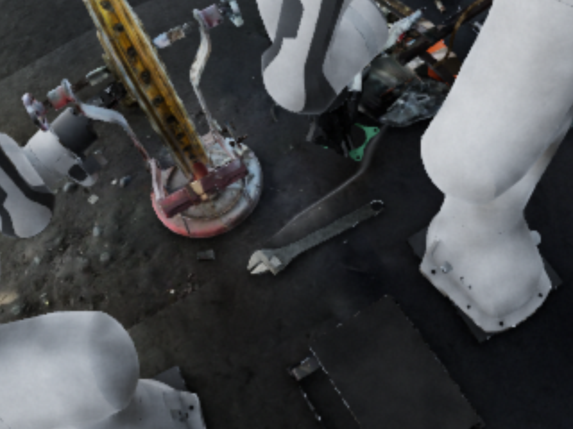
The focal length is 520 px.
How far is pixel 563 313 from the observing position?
722mm

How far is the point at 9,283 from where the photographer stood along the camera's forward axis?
0.96 m

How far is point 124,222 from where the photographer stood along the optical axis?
0.99m

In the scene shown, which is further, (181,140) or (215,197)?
(215,197)

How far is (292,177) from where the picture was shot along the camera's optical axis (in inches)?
38.68

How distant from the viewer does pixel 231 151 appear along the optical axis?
2.318 feet

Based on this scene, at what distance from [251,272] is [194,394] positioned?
0.21 metres

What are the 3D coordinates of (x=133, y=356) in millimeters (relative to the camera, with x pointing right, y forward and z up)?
(-136, 442, -129)

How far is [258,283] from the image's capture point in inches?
32.58

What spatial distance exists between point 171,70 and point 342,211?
58.8cm

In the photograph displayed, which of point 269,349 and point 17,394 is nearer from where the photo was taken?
point 17,394

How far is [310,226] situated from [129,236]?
359mm

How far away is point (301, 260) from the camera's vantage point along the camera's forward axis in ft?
2.74

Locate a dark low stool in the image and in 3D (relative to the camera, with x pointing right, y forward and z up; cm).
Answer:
(427, 406), at (16.6, 56.7, -22.5)

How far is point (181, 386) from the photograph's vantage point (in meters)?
0.75

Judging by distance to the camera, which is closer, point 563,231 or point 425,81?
point 563,231

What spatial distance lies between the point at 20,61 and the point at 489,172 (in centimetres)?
134.4

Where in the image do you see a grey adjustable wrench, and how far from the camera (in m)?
(299, 247), 0.838 m

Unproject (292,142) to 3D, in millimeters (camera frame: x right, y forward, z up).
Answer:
(13, 1023, 143)
